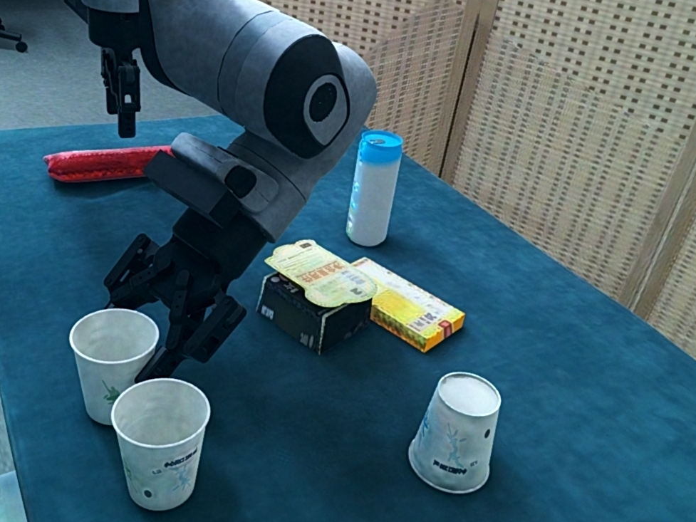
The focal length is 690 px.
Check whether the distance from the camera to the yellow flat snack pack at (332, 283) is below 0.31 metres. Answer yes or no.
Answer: No
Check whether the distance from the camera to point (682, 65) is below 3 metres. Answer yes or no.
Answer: Yes
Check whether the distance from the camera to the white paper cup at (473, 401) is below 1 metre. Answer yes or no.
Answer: Yes
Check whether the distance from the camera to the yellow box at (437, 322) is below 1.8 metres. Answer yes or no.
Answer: Yes
